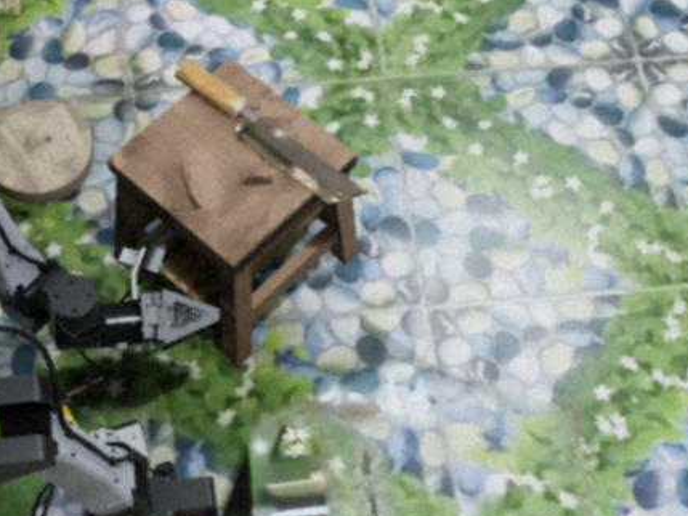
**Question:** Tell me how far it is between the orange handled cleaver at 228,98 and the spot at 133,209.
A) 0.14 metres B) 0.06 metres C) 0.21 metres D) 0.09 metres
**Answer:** C) 0.21 metres

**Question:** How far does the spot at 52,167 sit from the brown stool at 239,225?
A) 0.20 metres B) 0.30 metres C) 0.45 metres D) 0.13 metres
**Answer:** C) 0.45 metres

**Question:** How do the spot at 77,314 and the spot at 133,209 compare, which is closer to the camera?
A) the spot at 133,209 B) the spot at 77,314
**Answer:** B) the spot at 77,314

